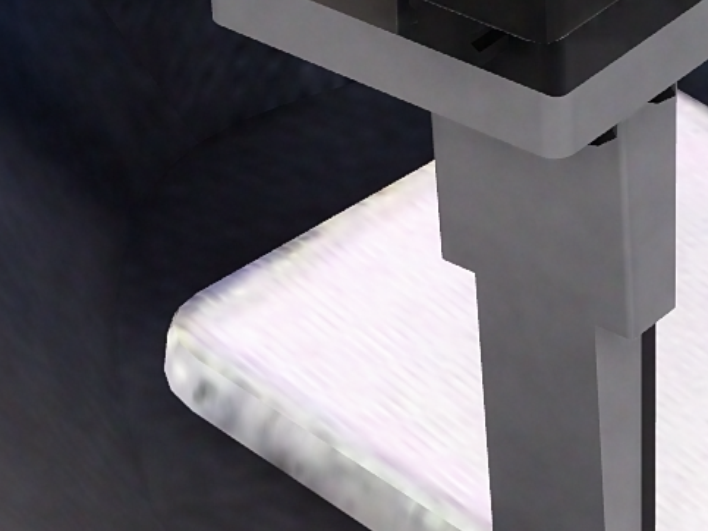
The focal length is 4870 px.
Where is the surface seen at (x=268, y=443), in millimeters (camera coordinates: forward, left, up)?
(492, 9, -18)

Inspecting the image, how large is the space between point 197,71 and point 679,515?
0.085 meters

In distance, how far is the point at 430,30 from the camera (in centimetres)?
38.4

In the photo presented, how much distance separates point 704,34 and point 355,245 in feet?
0.389

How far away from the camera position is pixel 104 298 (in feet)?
1.671

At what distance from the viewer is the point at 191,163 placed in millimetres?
532

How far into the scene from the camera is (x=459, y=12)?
378 millimetres

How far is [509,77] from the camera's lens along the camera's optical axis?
15.18 inches

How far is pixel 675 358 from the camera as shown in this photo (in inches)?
19.74

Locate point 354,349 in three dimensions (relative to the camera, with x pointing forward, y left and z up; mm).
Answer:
(497, 0, -9)

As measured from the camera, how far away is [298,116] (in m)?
0.541

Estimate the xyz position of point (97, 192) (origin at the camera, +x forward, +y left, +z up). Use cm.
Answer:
(51.7, 2.7, 0.8)

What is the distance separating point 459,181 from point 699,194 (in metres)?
0.102

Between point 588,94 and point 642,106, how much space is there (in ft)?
0.078

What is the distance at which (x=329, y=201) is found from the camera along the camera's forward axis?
20.85 inches

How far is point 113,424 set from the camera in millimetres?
492
